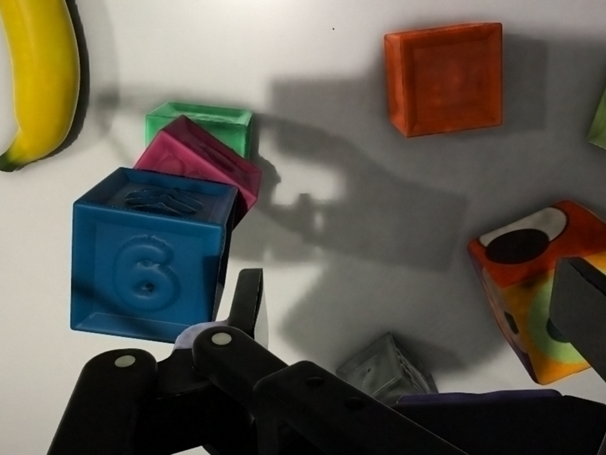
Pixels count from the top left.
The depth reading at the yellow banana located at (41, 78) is 299 mm.
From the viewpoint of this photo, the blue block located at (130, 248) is 200 mm away.
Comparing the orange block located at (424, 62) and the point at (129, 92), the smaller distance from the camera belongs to the orange block located at (424, 62).
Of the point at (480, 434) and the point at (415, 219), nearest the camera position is the point at (480, 434).
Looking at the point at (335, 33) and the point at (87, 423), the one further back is the point at (335, 33).
